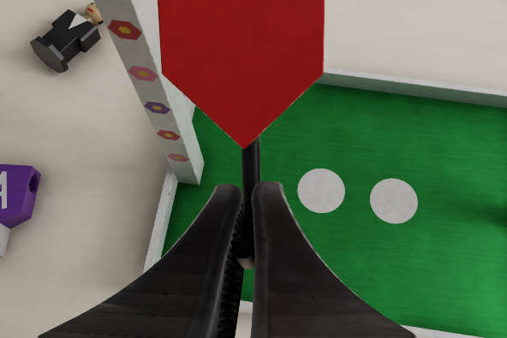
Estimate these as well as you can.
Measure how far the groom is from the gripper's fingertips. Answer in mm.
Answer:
295
